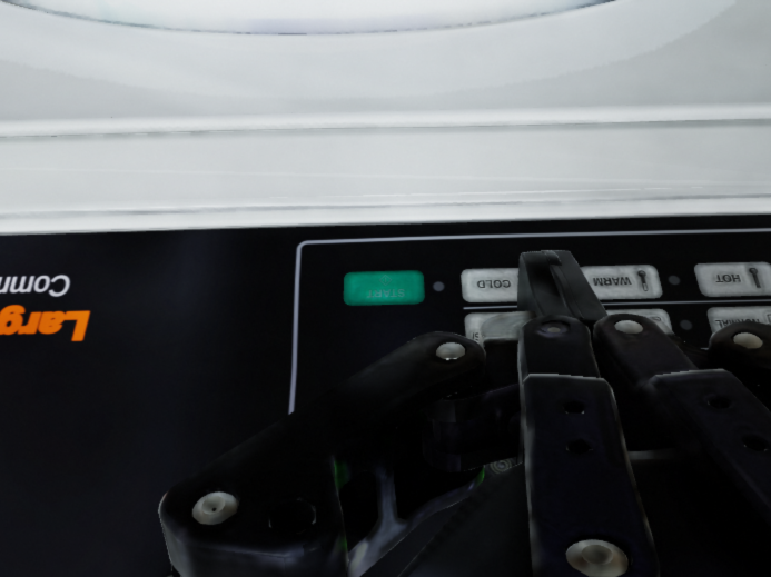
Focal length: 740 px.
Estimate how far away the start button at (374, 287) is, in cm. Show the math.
Actual size ≈ 2.3 cm
Endpoints: (344, 288), (423, 286)
Apparent size = √((423 - 344)² + (288 - 286)²) = 79 px
Distance = focal length × actual size / apparent size = 740 × 2.3 / 79 = 21.5 cm
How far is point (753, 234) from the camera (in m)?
0.223
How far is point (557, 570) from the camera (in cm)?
7.2
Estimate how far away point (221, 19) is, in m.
0.305
